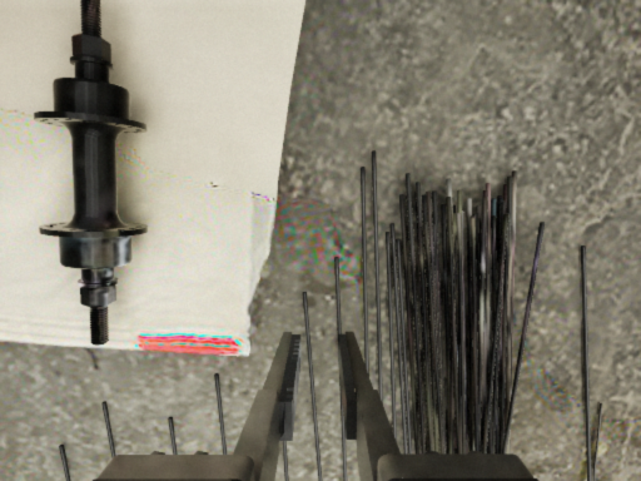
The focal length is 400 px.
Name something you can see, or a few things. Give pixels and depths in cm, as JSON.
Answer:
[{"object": "thin black rods", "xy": [496, 321], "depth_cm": 19.6}, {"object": "black hub", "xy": [99, 100], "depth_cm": 16.1}]

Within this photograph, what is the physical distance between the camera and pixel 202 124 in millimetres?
193

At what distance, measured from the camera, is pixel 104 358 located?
21.4 cm

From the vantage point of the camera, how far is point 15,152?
0.195 m

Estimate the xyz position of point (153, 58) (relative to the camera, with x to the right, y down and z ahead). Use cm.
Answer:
(-8.0, -8.7, 18.9)

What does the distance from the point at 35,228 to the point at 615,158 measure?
28.9 centimetres

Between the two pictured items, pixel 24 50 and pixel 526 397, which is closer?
pixel 24 50

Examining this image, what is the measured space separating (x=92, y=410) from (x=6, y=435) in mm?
51

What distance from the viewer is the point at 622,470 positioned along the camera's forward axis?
0.724 ft

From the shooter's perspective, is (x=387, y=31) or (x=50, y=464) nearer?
(x=387, y=31)

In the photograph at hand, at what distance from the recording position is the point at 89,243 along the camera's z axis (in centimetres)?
16.6

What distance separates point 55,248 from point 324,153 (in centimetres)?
14.2

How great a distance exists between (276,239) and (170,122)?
0.251 ft

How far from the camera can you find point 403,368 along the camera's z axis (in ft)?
0.693

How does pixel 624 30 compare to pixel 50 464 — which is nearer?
pixel 624 30

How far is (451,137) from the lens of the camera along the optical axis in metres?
0.197

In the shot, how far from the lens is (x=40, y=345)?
213 millimetres

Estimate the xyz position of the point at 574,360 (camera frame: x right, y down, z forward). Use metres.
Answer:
(0.135, 0.064, 0.212)
